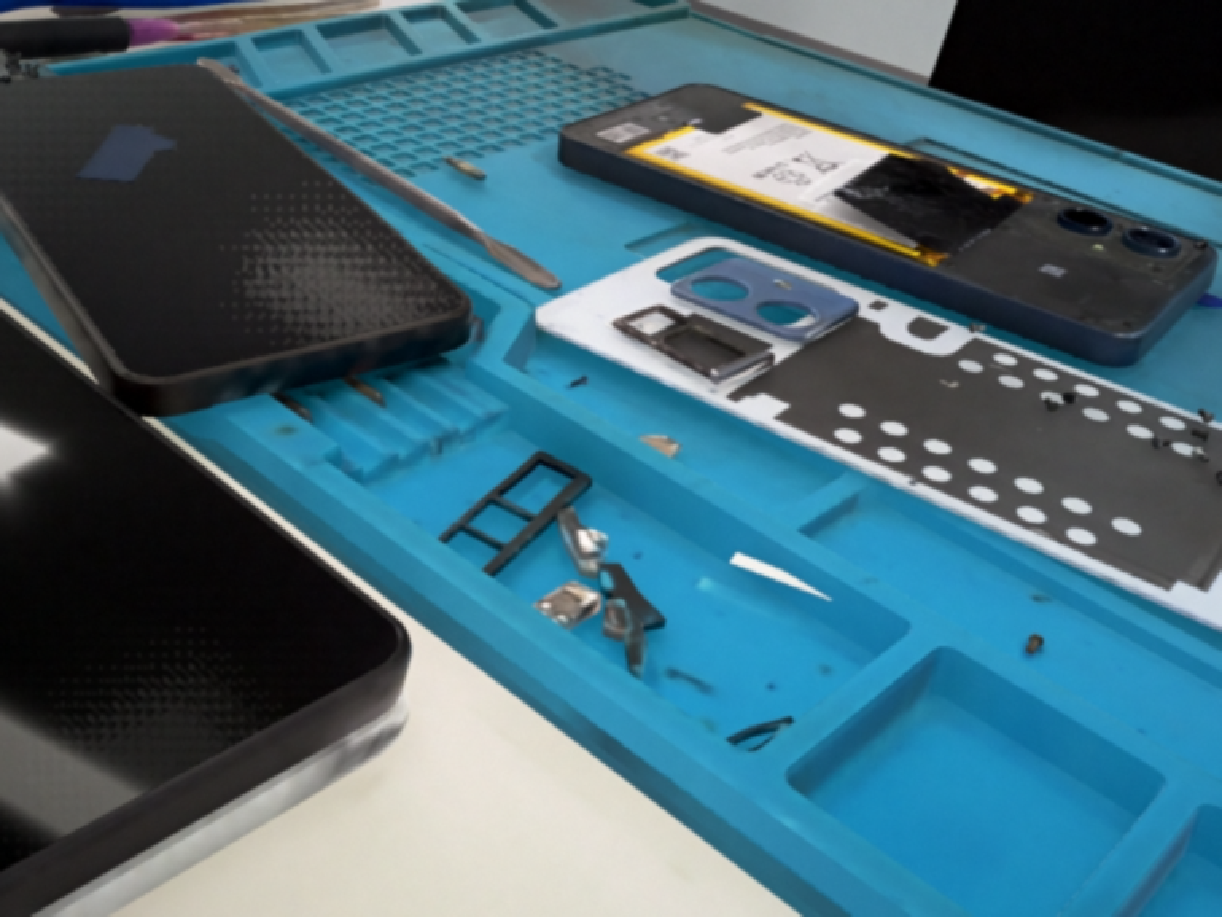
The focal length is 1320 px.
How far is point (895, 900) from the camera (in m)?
0.158
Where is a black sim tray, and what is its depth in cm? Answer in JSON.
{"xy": [581, 481], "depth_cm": 23.6}
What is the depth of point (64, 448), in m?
0.214
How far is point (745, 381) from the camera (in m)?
0.268
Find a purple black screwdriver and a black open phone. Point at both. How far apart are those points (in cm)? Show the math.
Purple black screwdriver: pixel (70, 32), depth: about 40.8 cm
Black open phone: pixel (710, 136), depth: about 37.2 cm
Gap across the image: about 19.9 cm
Depth gap = 40.8 - 37.2 = 3.6 cm
Distance = sqrt(gap across the image^2 + depth gap^2) = sqrt(19.9^2 + 3.6^2) = 20.2 cm
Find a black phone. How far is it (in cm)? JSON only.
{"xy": [96, 169], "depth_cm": 29.6}
